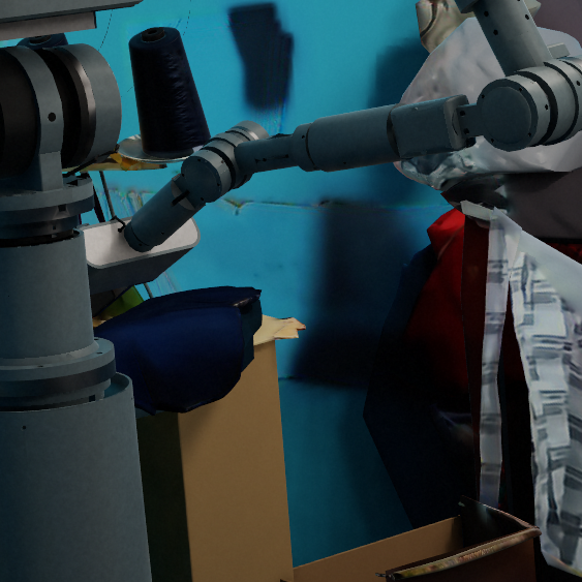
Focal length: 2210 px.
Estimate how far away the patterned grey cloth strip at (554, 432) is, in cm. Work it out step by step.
Real size ≈ 41.9 cm
Opposite edges: (553, 567), (556, 250)
Size in the image = √((556 − 553)² + (567 − 250)²) = 317 px
Depth = focal length × real size / size in the image = 2210 × 41.9 / 317 = 292.1 cm
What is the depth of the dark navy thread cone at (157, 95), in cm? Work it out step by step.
Real size ≈ 7.5 cm
Opposite edges: (136, 102), (195, 84)
Size in the image = √((195 − 136)² + (102 − 84)²) = 62 px
Depth = focal length × real size / size in the image = 2210 × 7.5 / 62 = 267.3 cm
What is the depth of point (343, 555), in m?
2.802
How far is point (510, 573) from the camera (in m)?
2.660
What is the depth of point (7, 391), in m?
1.910
